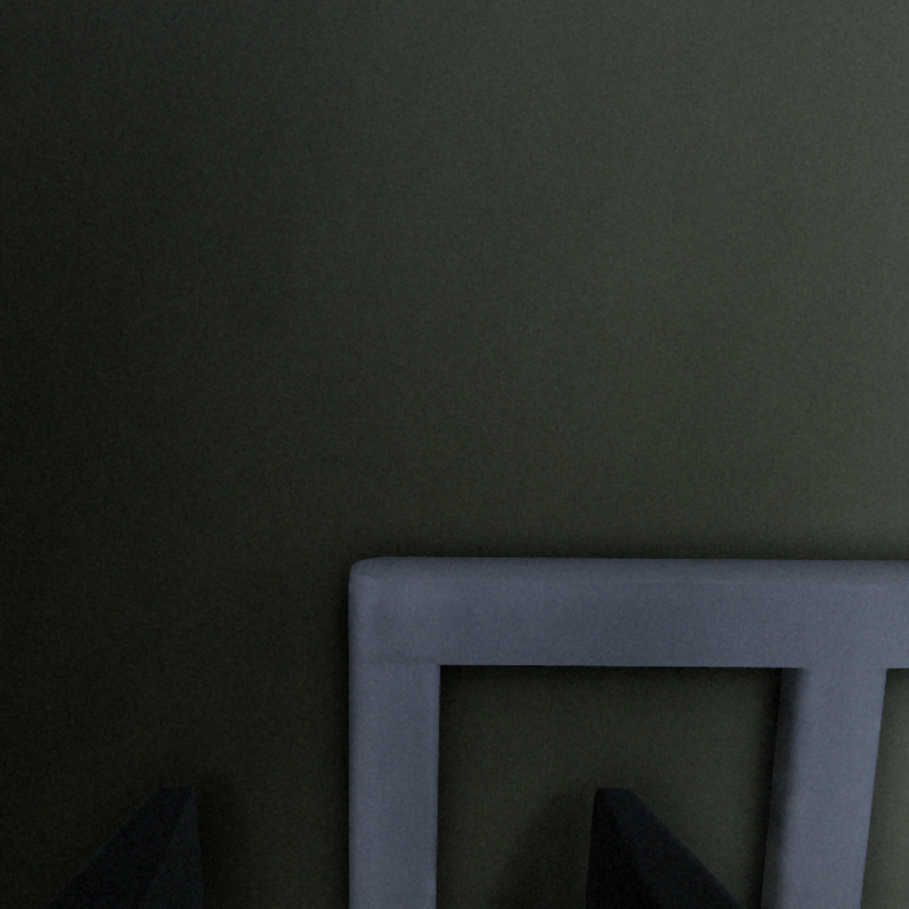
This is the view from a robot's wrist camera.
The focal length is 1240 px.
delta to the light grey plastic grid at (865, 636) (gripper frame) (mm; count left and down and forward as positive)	-40, -16, 8
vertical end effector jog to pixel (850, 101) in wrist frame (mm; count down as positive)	-58
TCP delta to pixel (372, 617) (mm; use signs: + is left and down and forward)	2, -17, 8
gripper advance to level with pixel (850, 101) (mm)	22
